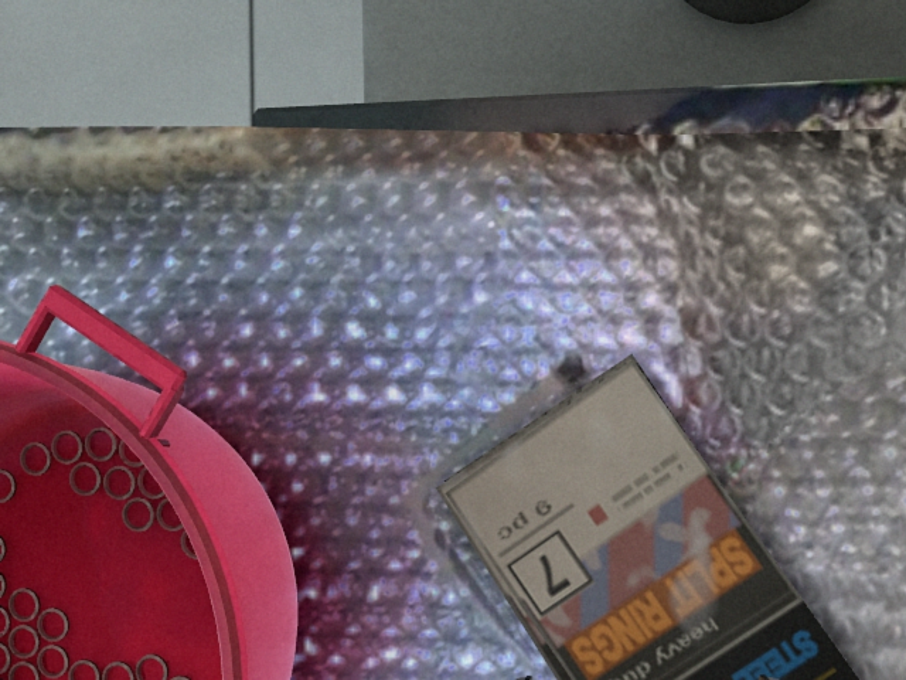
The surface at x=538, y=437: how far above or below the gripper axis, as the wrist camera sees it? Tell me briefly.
Should be 42 mm up.
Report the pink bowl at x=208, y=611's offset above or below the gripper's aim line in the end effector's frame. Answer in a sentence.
The TCP, moving up or down in gripper coordinates to center on the pink bowl at x=208, y=611, needs to go 14 mm down.
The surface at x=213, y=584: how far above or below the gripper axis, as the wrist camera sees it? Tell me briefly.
Should be 14 mm up.
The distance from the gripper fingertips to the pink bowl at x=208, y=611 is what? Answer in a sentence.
The gap is 176 mm.
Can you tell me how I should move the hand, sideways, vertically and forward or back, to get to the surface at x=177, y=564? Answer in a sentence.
Head 141 mm to the left, 0 mm up and 118 mm forward.
